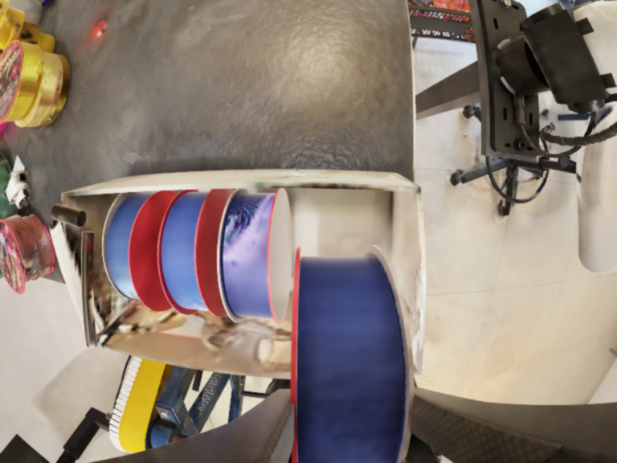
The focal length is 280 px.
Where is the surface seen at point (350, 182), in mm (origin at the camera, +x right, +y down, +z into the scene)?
(22, -25, 142)

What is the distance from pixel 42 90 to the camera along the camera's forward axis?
0.17 m

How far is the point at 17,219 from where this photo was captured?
225 millimetres

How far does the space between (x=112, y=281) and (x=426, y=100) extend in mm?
556

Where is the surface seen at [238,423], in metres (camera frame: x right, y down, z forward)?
(-0.011, 0.031, 0.036)

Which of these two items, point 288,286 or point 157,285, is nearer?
point 157,285

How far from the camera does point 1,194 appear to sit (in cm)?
22.1

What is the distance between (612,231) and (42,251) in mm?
1115

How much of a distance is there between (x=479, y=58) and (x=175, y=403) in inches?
27.11

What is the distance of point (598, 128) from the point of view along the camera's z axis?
345 millimetres

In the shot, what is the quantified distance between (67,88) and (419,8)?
2.278 feet

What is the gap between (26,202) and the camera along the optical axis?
0.805 feet

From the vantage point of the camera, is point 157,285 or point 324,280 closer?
point 324,280

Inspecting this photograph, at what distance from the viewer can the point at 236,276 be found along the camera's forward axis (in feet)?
0.50

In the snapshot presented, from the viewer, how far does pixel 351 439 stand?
0.172ft

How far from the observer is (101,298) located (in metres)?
0.19

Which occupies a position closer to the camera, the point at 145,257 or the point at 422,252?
the point at 422,252
